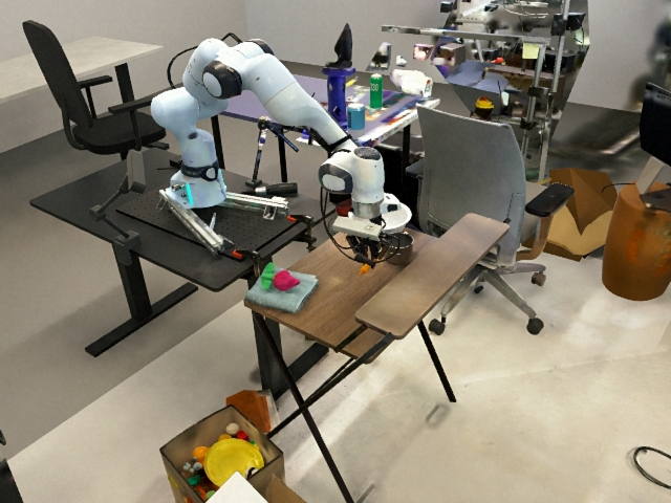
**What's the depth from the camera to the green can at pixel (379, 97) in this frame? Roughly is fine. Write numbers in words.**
two hundred ninety centimetres

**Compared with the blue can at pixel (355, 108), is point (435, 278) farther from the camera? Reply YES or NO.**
NO

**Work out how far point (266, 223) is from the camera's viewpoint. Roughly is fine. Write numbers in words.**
two hundred eight centimetres

